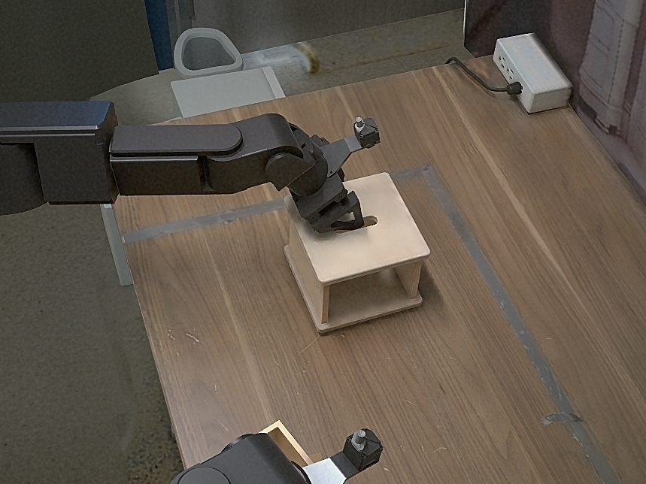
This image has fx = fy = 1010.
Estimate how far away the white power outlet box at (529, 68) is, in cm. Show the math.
Real size ≈ 14.9 cm
Edge pixels: (508, 36), (556, 108)
Apparent size = sqrt((556 - 508)^2 + (108 - 36)^2) = 87 px
Distance = focal length * real size / apparent size = 1010 * 14.9 / 87 = 173.0 cm
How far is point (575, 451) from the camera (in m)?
1.228
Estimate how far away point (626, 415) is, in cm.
126.3
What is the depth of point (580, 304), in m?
1.375
